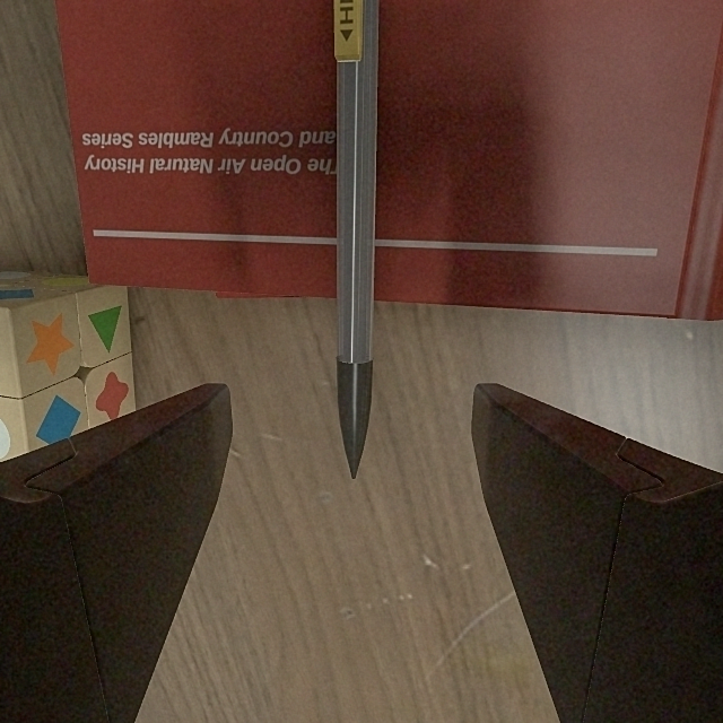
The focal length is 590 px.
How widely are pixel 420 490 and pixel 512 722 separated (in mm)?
92

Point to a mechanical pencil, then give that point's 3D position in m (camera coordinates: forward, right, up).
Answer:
(353, 203), at (0.124, -0.002, 0.033)

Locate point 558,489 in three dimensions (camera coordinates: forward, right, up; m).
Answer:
(0.071, 0.024, -0.015)

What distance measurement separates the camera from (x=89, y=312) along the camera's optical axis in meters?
0.178

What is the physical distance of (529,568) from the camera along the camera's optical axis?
0.081 m

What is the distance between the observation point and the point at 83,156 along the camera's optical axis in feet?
0.475

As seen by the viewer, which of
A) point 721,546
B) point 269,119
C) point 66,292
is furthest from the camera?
point 66,292

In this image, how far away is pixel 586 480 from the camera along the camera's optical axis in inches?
2.51

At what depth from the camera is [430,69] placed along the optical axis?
12.0 centimetres

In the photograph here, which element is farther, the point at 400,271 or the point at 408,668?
the point at 408,668

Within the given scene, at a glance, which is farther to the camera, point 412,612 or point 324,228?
point 412,612

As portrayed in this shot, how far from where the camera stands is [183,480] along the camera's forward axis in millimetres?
84

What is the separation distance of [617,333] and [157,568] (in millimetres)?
133

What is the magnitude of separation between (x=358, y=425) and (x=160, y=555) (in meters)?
0.067

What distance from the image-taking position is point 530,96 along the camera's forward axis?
0.385 feet

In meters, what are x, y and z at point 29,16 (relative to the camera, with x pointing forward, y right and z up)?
(0.178, -0.100, 0.104)

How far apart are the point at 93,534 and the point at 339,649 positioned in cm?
17.7

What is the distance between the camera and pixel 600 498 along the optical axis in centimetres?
6.1
